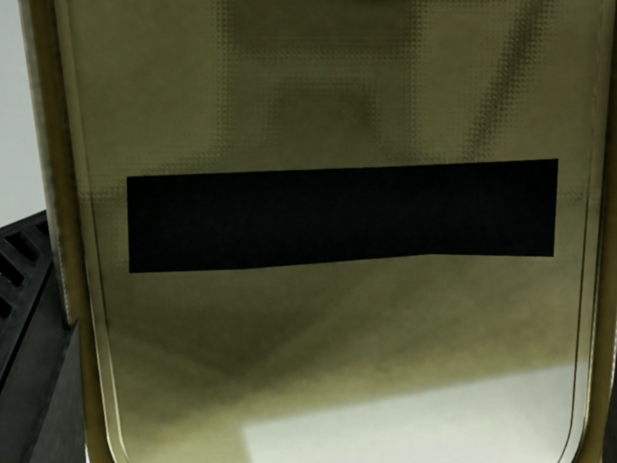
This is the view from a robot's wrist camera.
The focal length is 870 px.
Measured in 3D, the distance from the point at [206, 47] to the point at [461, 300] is 4cm.
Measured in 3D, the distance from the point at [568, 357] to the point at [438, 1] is 4cm.
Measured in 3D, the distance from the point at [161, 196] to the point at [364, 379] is 3cm.
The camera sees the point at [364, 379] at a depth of 9cm.
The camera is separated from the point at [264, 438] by 9cm.
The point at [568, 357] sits 9cm from the camera.
